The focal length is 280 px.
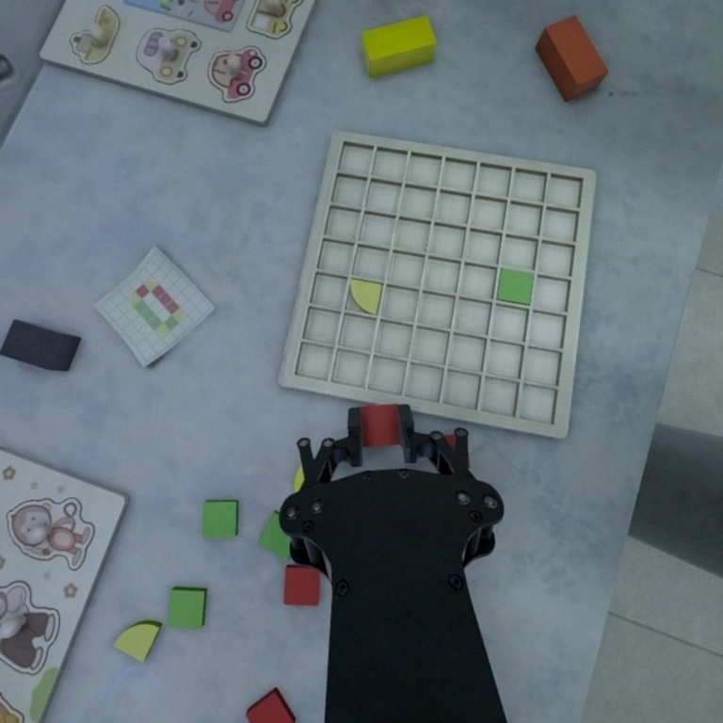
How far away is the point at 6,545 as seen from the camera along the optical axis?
8.28 inches

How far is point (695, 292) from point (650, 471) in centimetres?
108.6

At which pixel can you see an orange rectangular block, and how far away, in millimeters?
(557, 45), 230 millimeters

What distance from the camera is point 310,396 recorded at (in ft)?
0.727

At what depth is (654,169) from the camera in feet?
0.767

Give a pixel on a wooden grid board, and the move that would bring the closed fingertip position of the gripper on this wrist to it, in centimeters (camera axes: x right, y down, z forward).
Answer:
[440, 241], offset (5.4, -13.6, 5.3)

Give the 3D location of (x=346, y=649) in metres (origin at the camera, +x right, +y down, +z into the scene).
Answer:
(-0.004, 0.079, 0.076)

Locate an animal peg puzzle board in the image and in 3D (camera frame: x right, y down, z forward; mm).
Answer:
[31,690], at (-239, 238, 200)

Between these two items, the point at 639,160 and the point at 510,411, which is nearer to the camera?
the point at 510,411

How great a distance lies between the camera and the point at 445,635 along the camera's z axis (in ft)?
0.254

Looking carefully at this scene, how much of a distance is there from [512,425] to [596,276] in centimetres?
14.2

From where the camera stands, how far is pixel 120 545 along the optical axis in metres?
0.214

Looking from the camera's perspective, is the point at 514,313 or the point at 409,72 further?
the point at 409,72

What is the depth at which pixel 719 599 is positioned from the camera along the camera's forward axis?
2.864 feet

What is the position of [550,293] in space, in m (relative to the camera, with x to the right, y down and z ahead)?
(0.152, -0.055, 0.223)

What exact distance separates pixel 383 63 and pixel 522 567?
42.4cm

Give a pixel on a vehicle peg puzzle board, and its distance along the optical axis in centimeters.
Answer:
(205, 19), 25.1 centimeters

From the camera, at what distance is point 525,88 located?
24.4cm

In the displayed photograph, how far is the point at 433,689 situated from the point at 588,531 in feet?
0.692

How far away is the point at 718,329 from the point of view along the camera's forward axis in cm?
95.5

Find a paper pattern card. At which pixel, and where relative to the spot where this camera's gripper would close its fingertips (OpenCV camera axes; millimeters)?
[152, 324], offset (-185, -68, 53)
